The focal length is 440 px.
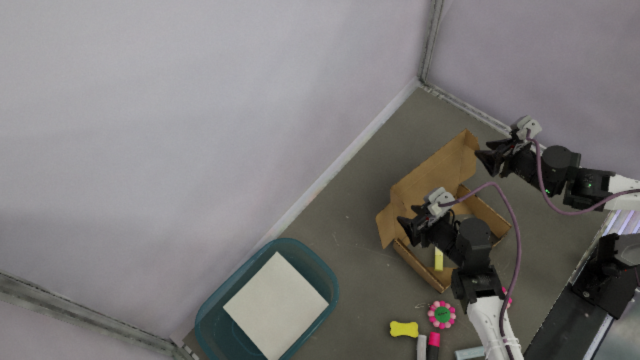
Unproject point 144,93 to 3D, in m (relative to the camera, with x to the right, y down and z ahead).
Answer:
(-0.261, -0.129, 0.651)

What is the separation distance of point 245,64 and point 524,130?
1.900 ft

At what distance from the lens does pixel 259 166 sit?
1.055 meters

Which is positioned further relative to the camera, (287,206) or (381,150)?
(381,150)

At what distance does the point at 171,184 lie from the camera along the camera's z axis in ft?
2.710

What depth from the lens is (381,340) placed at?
1149 mm

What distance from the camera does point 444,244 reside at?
0.899 meters

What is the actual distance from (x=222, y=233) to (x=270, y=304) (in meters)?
0.248

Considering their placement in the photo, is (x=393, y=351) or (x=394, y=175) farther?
(x=394, y=175)

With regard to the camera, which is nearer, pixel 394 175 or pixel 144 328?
pixel 144 328

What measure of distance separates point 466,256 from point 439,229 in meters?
0.090

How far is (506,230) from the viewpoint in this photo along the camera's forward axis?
3.996 ft

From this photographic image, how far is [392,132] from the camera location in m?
1.456

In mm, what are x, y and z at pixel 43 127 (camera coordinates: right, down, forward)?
(-350, -66, 554)

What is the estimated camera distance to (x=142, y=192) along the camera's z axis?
2.539 ft

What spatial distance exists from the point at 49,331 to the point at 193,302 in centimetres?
54.5

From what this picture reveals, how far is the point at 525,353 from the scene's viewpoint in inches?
43.77
